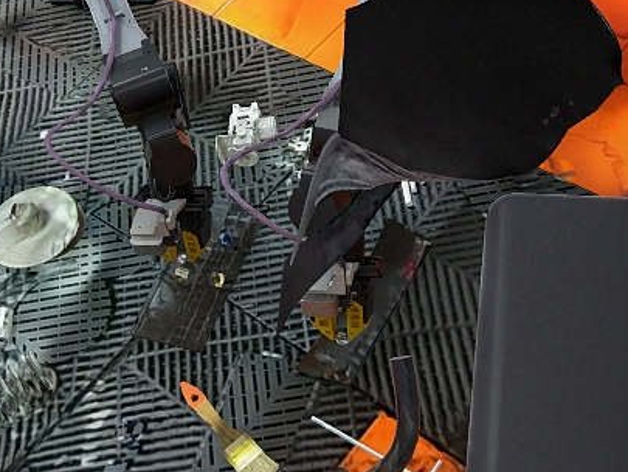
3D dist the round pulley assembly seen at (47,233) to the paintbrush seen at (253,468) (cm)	44.3
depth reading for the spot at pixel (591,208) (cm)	78.5
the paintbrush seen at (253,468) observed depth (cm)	112.4
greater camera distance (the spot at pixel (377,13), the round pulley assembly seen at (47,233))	round pulley assembly seen at (47,233)
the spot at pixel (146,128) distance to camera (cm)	115.4
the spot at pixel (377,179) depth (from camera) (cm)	94.8
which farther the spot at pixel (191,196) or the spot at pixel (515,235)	spot at pixel (191,196)
